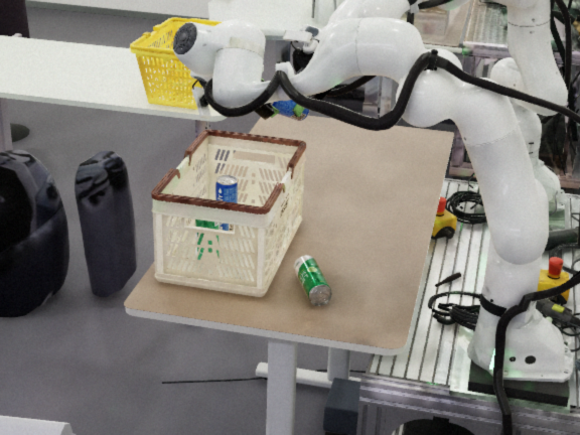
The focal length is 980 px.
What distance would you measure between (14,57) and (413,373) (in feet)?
6.688

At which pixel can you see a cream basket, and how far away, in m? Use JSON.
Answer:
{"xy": [243, 271], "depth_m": 2.162}

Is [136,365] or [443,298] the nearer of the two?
[443,298]

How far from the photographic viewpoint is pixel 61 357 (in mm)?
3390

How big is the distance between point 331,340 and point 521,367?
417mm

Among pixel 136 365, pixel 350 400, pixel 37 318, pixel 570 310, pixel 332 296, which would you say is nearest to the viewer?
pixel 332 296

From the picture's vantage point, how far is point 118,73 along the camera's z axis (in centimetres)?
333.9

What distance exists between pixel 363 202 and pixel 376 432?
63.0cm

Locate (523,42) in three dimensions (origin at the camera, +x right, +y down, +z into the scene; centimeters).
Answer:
(61.1, -45.8, 255.2)

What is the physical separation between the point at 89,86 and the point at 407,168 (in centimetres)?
114.5

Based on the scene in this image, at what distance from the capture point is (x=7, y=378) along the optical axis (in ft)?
10.759

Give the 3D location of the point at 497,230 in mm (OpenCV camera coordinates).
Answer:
(397, 24, 1861)

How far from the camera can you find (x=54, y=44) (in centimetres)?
359.6

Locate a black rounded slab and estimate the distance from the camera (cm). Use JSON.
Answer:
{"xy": [103, 234], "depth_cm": 359.1}

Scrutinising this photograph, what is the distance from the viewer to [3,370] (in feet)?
10.888

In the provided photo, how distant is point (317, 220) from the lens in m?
2.411

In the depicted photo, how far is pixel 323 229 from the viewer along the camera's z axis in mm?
2369

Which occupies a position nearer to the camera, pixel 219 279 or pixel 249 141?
pixel 219 279

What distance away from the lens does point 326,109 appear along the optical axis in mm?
1832
